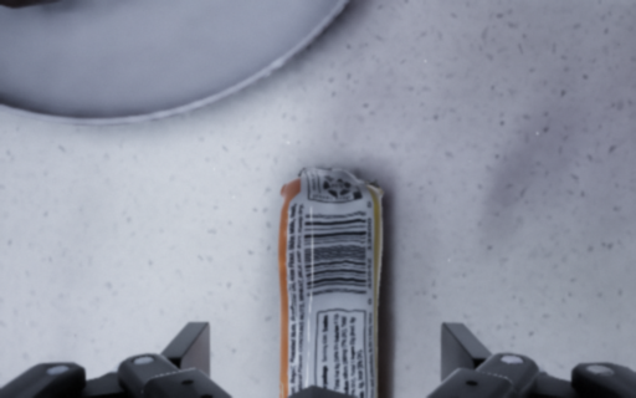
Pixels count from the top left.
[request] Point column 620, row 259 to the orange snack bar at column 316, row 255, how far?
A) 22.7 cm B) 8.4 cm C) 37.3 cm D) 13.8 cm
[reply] D
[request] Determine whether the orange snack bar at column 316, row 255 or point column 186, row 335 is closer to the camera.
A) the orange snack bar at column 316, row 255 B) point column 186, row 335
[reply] B
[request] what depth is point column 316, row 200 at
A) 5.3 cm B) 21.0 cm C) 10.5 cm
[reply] B
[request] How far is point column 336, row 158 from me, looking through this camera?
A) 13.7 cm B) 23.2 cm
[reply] B
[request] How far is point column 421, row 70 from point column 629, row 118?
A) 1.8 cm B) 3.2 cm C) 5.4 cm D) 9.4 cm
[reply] D
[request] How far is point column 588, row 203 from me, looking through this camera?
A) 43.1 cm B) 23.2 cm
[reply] B
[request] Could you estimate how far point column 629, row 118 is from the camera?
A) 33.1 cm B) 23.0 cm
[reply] B
